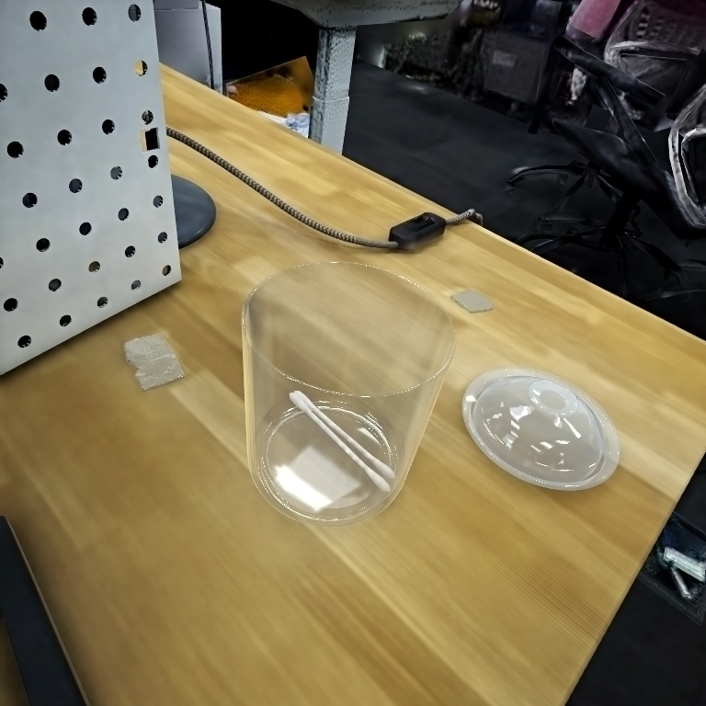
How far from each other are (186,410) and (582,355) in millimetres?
273

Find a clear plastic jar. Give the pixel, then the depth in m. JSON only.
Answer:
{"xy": [388, 344], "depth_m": 0.276}

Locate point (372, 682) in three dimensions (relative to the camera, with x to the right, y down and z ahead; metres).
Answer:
(0.008, 0.129, 0.211)

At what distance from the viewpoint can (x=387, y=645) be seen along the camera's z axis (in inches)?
8.75

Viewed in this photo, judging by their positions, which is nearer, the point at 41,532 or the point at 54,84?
the point at 41,532

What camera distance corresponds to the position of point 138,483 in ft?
0.862

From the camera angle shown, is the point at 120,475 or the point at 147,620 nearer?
the point at 147,620

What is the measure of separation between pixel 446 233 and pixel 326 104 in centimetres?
87.2

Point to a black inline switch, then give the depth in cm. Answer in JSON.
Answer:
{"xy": [416, 237], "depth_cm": 45.8}

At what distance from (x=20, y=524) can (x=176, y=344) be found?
0.134 m

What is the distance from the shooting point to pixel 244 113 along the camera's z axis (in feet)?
2.176

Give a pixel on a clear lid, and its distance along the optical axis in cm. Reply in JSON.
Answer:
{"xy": [545, 429], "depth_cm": 29.7}

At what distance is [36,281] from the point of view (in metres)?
0.292

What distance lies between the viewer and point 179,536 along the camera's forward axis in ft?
0.806

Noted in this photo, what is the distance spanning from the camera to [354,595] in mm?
236

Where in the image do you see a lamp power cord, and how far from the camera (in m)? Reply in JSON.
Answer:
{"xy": [356, 240], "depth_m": 0.446}

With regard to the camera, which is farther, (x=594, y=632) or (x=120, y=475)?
(x=120, y=475)

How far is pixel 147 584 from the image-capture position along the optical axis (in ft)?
0.748

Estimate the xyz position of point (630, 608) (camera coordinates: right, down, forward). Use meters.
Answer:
(0.532, 0.490, 1.036)

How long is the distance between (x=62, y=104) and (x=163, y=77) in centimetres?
53.7

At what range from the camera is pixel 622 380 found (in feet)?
1.221
